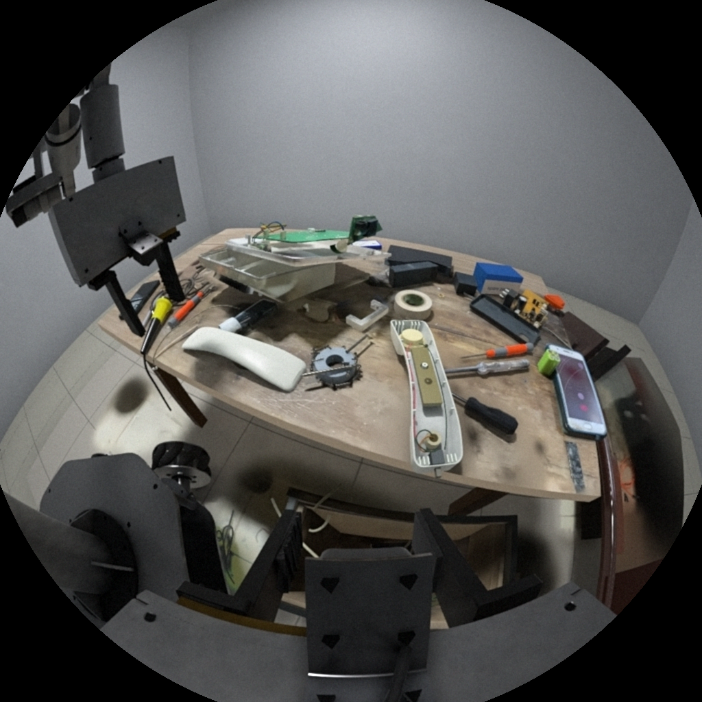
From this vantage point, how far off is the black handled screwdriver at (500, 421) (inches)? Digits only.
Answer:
9.5
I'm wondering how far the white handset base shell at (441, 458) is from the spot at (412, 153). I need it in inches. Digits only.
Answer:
72.1
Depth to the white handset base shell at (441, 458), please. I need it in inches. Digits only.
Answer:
8.3
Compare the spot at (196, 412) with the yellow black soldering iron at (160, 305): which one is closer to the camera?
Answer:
yellow black soldering iron at (160, 305)
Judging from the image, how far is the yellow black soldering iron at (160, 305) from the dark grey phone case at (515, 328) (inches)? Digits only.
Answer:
25.1
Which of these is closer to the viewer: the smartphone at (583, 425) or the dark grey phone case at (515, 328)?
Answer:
smartphone
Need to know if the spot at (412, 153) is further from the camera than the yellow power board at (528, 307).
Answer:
yes
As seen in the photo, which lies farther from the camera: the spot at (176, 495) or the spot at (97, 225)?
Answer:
spot at (176, 495)
